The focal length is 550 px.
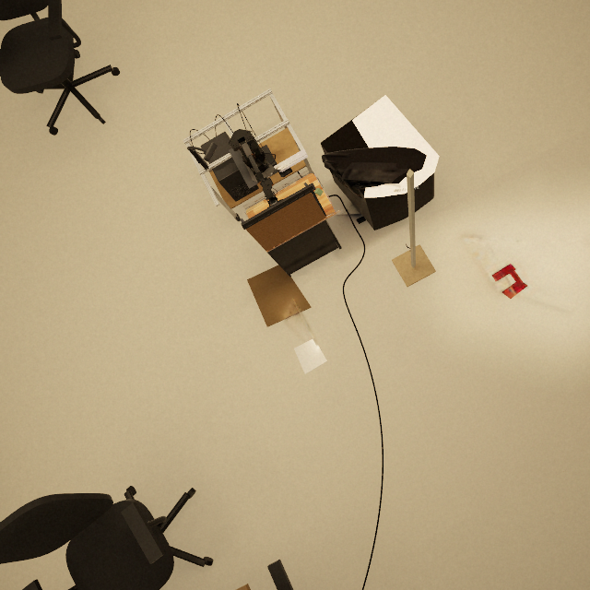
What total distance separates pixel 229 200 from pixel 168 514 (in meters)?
1.798

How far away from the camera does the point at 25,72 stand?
133.35 inches

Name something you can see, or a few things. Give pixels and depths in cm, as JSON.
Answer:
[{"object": "black jacket", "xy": [366, 166], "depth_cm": 273.3}, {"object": "large box", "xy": [374, 124], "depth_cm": 281.1}]

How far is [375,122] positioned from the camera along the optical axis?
2.813 metres

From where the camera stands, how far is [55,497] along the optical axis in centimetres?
221.7

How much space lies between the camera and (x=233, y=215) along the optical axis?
3.297 metres

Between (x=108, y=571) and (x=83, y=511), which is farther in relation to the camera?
(x=108, y=571)

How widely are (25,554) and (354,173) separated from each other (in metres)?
2.310

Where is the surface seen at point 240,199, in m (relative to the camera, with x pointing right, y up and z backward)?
(-0.321, 0.559, -3.243)

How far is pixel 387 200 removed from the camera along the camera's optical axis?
287.2cm

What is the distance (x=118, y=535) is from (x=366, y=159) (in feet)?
7.204

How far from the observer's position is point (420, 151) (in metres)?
2.724

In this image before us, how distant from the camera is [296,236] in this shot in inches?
108.27

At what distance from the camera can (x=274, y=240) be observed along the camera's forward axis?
266.7 centimetres

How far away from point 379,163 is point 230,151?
768mm

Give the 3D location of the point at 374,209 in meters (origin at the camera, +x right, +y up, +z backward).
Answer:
(0.422, 0.452, -2.931)

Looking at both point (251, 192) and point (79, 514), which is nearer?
point (79, 514)
